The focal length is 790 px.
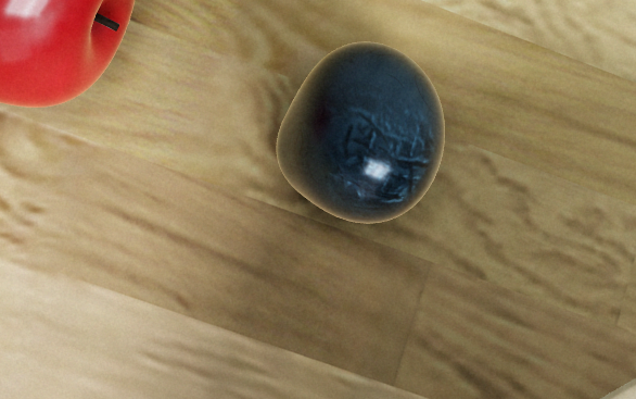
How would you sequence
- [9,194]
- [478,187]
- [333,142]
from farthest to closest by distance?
[478,187] → [9,194] → [333,142]

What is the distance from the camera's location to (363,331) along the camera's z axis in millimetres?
303

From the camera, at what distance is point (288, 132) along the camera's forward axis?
27.4 centimetres

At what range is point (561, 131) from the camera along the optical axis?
32.5cm

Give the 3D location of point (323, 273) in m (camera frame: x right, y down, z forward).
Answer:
(0.002, 0.029, 0.304)

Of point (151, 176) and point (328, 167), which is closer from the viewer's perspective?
point (328, 167)

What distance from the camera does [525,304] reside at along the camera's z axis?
1.025ft

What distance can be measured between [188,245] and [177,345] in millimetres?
37

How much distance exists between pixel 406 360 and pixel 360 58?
4.66 inches

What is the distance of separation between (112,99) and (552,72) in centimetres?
17.9

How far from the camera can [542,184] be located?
1.051 feet

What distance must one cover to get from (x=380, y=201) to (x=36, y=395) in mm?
143

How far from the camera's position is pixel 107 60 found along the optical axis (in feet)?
0.898

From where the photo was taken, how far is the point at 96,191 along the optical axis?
296mm

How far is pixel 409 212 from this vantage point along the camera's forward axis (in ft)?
1.021

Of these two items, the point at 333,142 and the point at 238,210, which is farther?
the point at 238,210

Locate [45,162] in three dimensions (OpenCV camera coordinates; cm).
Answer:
(-10.3, -1.4, 29.5)

